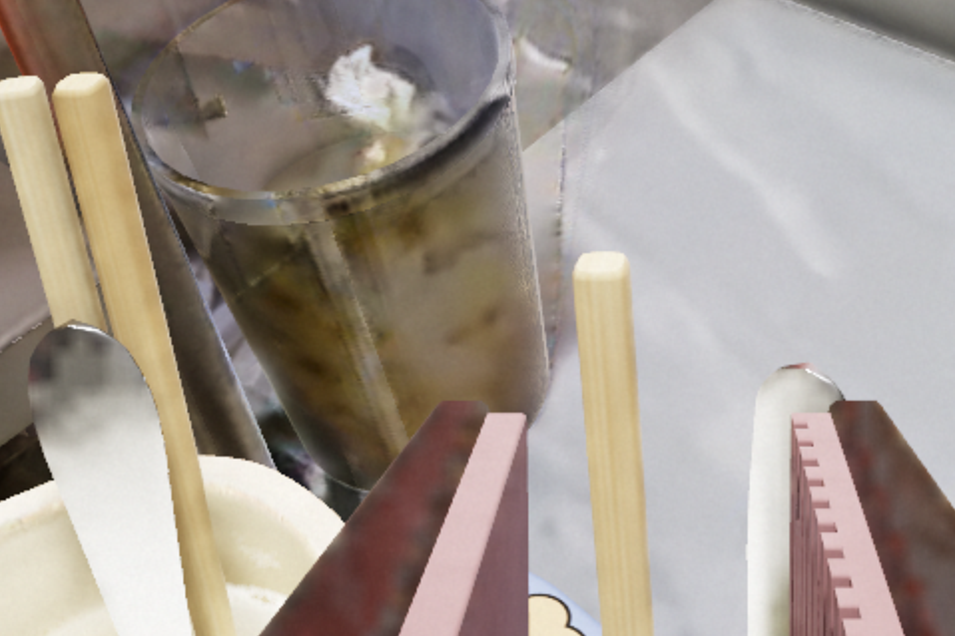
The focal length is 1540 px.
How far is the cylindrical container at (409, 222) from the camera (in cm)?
97.4
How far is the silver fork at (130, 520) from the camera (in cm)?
23.3
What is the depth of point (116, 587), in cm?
23.2
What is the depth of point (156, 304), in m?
0.222
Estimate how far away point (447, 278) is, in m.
0.970
